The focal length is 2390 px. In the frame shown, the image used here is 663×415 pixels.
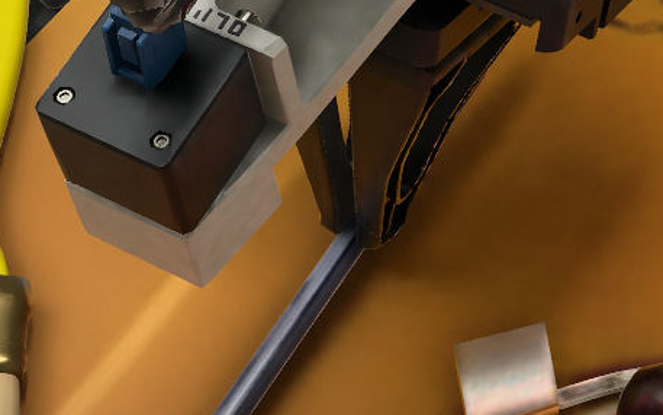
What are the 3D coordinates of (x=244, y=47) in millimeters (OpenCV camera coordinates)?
(-16, -29, 431)

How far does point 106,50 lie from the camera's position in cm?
42.4

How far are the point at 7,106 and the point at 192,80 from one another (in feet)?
0.56

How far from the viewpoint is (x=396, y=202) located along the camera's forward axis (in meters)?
0.55

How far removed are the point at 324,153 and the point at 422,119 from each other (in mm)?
32

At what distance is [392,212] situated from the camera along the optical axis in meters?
0.56

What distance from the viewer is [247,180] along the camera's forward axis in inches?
17.64

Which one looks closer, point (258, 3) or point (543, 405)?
point (258, 3)

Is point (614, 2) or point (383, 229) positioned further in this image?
point (383, 229)

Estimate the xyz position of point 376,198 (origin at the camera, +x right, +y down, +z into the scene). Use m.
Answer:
(0.010, -0.002, 0.535)

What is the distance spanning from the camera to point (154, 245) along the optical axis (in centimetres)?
45.2

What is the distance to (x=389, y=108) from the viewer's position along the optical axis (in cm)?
50.2

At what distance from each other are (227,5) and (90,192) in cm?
4.4

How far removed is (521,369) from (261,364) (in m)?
0.06

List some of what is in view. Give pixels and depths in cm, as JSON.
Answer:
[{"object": "small silvery-white block", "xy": [501, 393], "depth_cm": 53.0}]

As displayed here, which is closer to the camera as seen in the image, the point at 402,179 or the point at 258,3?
the point at 258,3

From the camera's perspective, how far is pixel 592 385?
53.3 cm

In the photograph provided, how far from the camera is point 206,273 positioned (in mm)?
455
